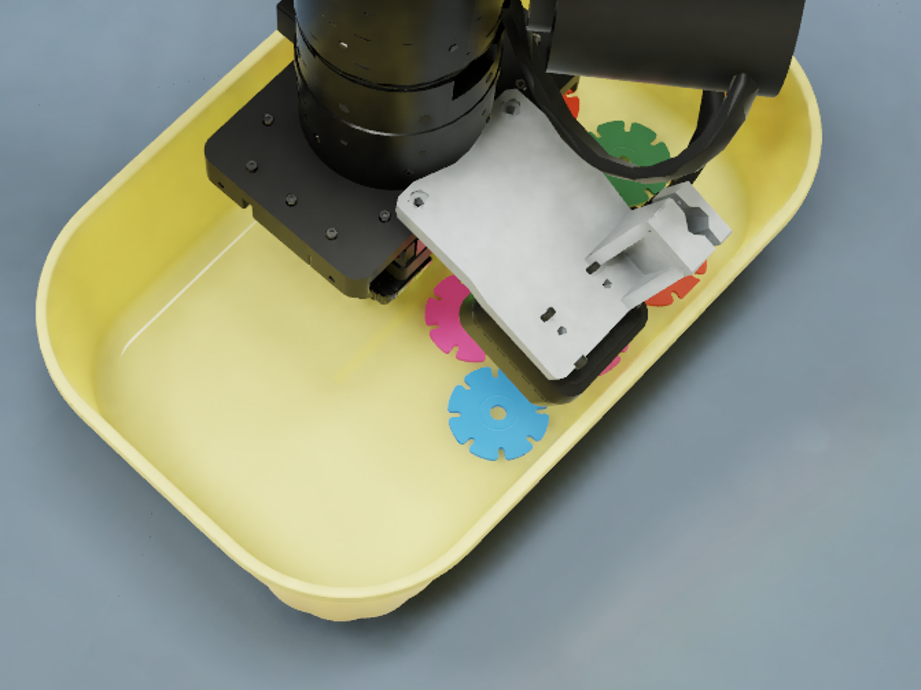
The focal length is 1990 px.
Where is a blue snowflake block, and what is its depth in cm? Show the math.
Position in the image: (498, 438)
Edges: (455, 387), (532, 448)
Apparent size = √((532 - 455)² + (448 - 387)²) = 98 px
True size ≈ 3.3 cm
Depth = focal length · true size / apparent size = 1990 · 3.3 / 98 = 67.0 cm
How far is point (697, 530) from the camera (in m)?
0.65
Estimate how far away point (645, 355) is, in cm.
59.8
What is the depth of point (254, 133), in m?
0.59
